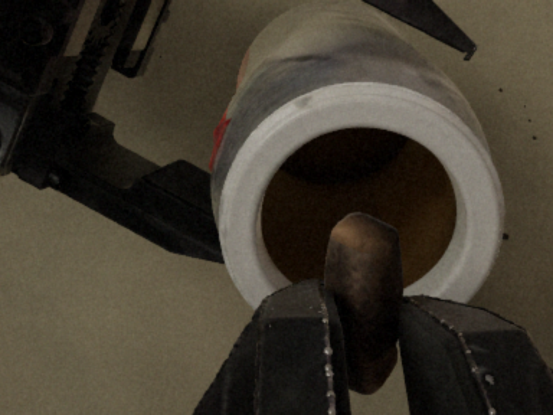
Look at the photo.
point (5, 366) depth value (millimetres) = 258
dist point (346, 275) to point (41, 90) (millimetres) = 98
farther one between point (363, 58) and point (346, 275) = point (363, 58)
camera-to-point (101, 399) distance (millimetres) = 253
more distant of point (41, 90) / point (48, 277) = point (48, 277)
